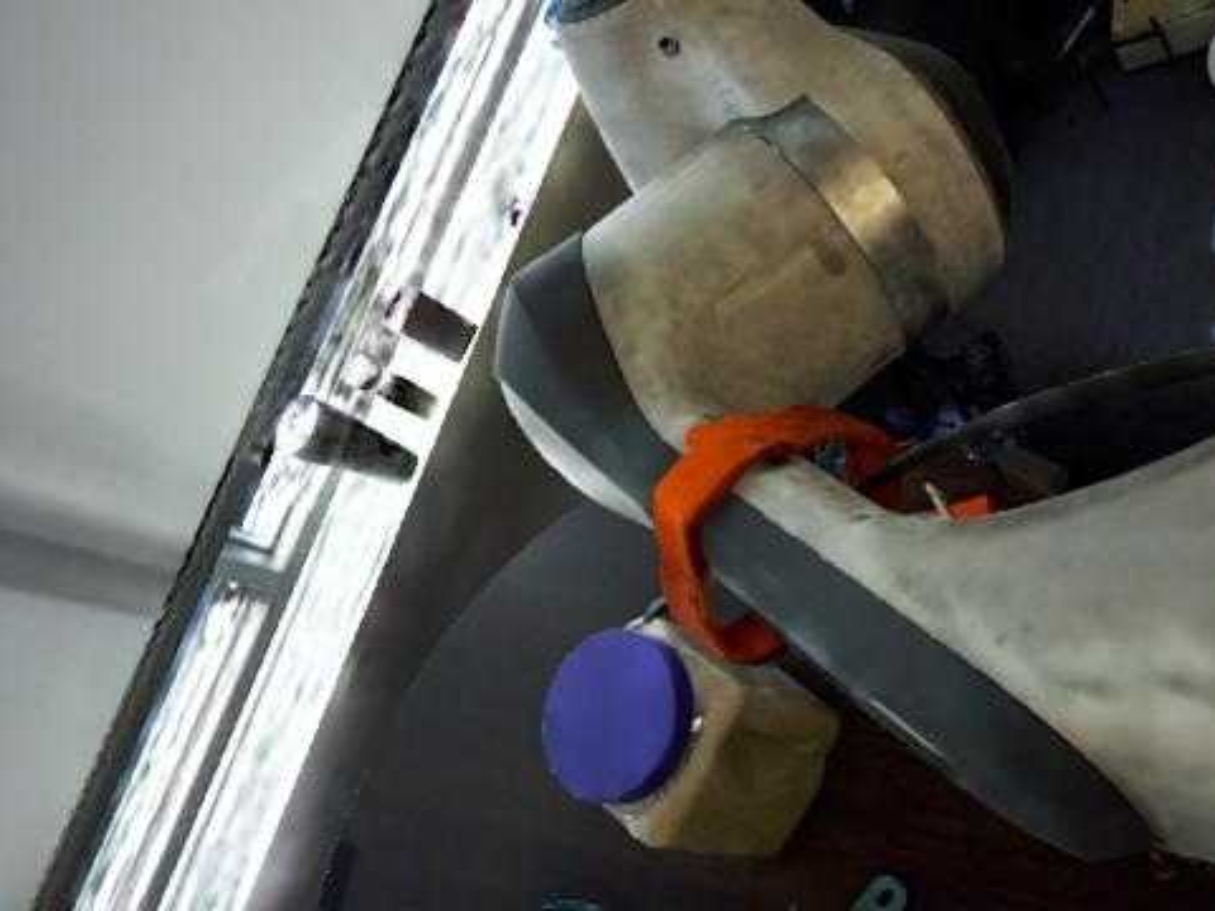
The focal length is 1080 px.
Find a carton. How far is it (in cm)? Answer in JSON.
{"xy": [449, 332], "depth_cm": 129.3}
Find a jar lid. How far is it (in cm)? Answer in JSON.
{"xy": [634, 735], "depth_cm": 56.3}
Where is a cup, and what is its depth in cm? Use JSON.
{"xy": [368, 454], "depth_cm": 122.8}
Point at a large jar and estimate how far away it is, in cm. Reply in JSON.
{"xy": [730, 768], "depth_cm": 59.7}
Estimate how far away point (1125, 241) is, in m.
1.367
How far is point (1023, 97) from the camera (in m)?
1.547
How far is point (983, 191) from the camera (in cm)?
32.7
